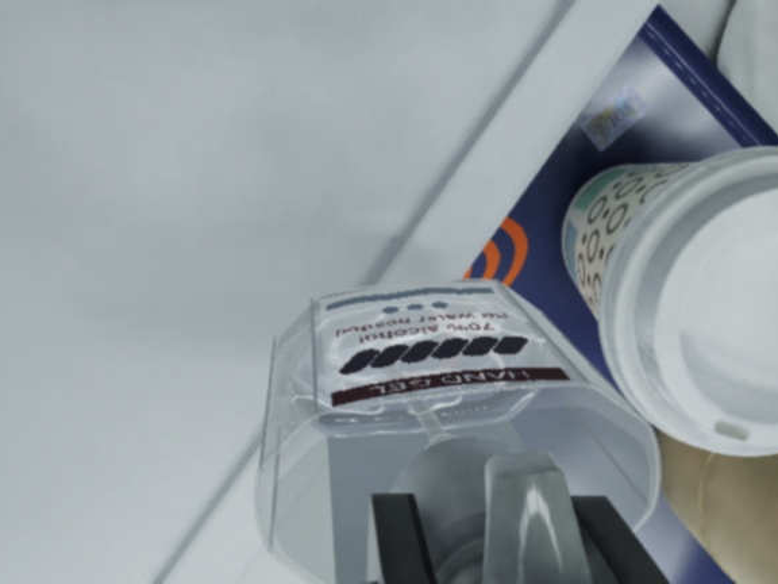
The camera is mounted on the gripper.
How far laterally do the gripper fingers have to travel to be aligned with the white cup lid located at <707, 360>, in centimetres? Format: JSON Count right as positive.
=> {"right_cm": 8.5}
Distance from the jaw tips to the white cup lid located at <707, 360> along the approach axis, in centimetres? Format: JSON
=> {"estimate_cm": 12.3}
